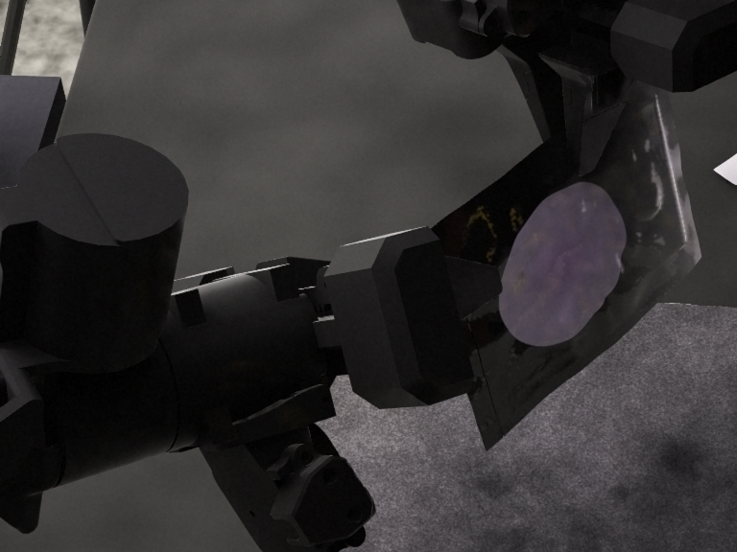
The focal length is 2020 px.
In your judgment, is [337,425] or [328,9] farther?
[328,9]

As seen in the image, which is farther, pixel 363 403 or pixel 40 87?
pixel 40 87

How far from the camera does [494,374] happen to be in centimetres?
91.9

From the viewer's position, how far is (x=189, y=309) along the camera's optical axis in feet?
2.423

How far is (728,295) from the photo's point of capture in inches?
41.97

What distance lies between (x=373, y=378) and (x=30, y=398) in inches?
4.95

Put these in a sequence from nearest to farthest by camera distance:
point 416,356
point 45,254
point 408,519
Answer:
point 45,254 → point 416,356 → point 408,519

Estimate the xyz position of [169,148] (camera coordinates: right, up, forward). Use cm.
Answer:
(-11.5, 7.4, 116.6)

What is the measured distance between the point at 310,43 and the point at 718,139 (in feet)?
0.831

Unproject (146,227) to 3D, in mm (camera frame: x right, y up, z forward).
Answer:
(-73, 16, 660)

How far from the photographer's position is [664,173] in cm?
95.1

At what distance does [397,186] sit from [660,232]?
21.2cm

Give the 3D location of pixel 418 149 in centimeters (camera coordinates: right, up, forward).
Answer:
(2.9, 7.3, 115.3)

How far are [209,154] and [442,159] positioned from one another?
134 millimetres

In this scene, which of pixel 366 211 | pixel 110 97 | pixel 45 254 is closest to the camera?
pixel 45 254

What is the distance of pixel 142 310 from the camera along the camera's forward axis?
0.680 m

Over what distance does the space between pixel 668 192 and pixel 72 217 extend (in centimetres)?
38.3

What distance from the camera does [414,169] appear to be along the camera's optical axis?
3.749 feet

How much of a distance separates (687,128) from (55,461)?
1.802 ft

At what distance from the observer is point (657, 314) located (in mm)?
1057

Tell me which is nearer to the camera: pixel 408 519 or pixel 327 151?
pixel 408 519

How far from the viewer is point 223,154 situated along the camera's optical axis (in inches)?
45.65

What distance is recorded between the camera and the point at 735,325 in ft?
3.441
